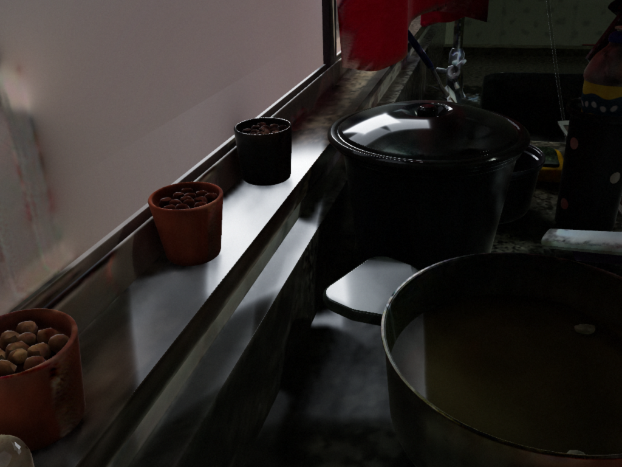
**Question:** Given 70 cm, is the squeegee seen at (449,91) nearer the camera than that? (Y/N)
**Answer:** N

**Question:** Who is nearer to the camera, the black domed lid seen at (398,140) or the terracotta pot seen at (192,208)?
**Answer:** terracotta pot

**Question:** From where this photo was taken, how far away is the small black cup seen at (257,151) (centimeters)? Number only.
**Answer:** 48.0

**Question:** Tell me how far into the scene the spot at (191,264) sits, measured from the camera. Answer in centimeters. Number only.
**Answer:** 38.1

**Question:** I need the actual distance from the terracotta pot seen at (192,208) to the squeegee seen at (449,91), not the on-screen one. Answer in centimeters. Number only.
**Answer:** 90.1

